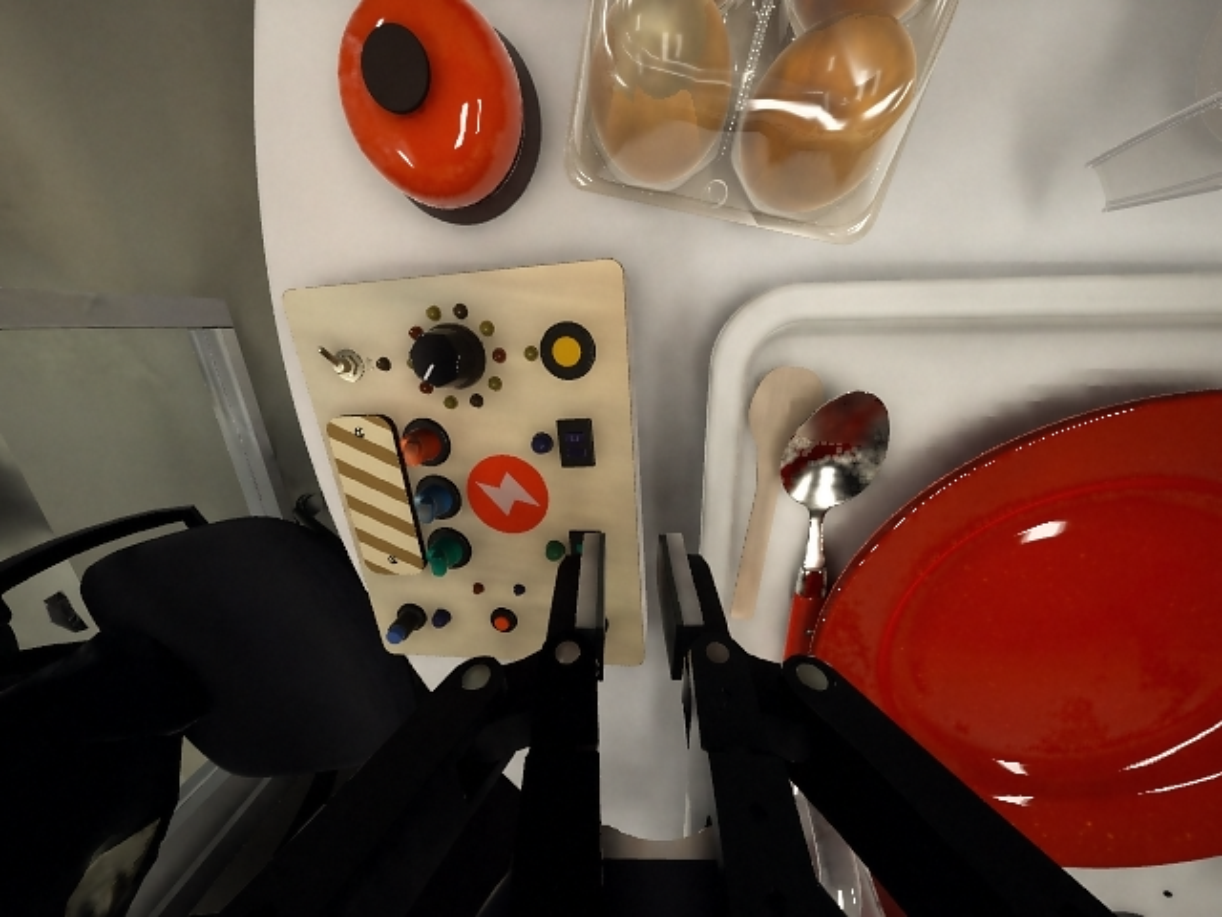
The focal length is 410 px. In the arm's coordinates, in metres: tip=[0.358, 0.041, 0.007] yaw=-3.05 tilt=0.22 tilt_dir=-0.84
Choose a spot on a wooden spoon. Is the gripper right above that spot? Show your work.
Wooden spoon: pixel (772, 434)
Going straight down, the gripper lands at: (645, 468)
Offset right in the image: about 0.057 m
Offset up in the image: about 0.023 m
Image right, in the arm's axes = (cos(yaw), sin(yaw)) = (cos(-3.05), sin(-3.05)) = (-0.996, -0.091)
Image up, in the arm's axes = (-sin(yaw), cos(yaw)) = (0.091, -0.996)
Move = offset right * image right + offset up * image up = 0.057 * (-0.996, -0.091) + 0.023 * (0.091, -0.996) = (-0.055, -0.028) m
Goal = tip + move = (0.358, 0.041) + (-0.055, -0.028) = (0.303, 0.013) m
Distance to move = sqrt((-0.055)^2 + (-0.028)^2) = 0.062 m
Lined up (within 0.02 m)? 0.062 >= 0.02, so no
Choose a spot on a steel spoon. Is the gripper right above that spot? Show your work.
Steel spoon: pixel (860, 421)
Going straight down, the gripper lands at: (645, 468)
Offset right in the image: about 0.087 m
Offset up in the image: about 0.033 m
Image right, in the arm's axes = (cos(yaw), sin(yaw)) = (cos(-3.05), sin(-3.05)) = (-0.996, -0.091)
Image up, in the arm's axes = (-sin(yaw), cos(yaw)) = (0.091, -0.996)
Move = offset right * image right + offset up * image up = 0.087 * (-0.996, -0.091) + 0.033 * (0.091, -0.996) = (-0.084, -0.041) m
Goal = tip + move = (0.358, 0.041) + (-0.084, -0.041) = (0.274, 0.000) m
Distance to move = sqrt((-0.084)^2 + (-0.041)^2) = 0.093 m
Lined up (within 0.02 m)? 0.093 >= 0.02, so no
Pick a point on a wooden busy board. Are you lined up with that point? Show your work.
Wooden busy board: pixel (482, 472)
Going straight down, the gripper lands at: (645, 468)
Offset right in the image: about -0.075 m
Offset up in the image: about 0.005 m
Image right, in the arm's axes = (cos(yaw), sin(yaw)) = (cos(-3.05), sin(-3.05)) = (-0.996, -0.091)
Image up, in the arm's axes = (-sin(yaw), cos(yaw)) = (0.091, -0.996)
Move = offset right * image right + offset up * image up = -0.075 * (-0.996, -0.091) + 0.005 * (0.091, -0.996) = (0.075, 0.002) m
Goal = tip + move = (0.358, 0.041) + (0.075, 0.002) = (0.433, 0.043) m
Distance to move = sqrt(0.075^2 + 0.002^2) = 0.075 m
Lined up (within 0.02 m)? 0.075 >= 0.02, so no
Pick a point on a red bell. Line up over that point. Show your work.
Red bell: pixel (419, 58)
Going straight down, the gripper lands at: (645, 468)
Offset right in the image: about -0.074 m
Offset up in the image: about 0.149 m
Image right, in the arm's axes = (cos(yaw), sin(yaw)) = (cos(-3.05), sin(-3.05)) = (-0.996, -0.091)
Image up, in the arm's axes = (-sin(yaw), cos(yaw)) = (0.091, -0.996)
Move = offset right * image right + offset up * image up = -0.074 * (-0.996, -0.091) + 0.149 * (0.091, -0.996) = (0.087, -0.142) m
Goal = tip + move = (0.358, 0.041) + (0.087, -0.142) = (0.445, -0.101) m
Distance to move = sqrt(0.087^2 + (-0.142)^2) = 0.167 m
Lined up already (within 0.02 m)? 0.167 >= 0.02, so no
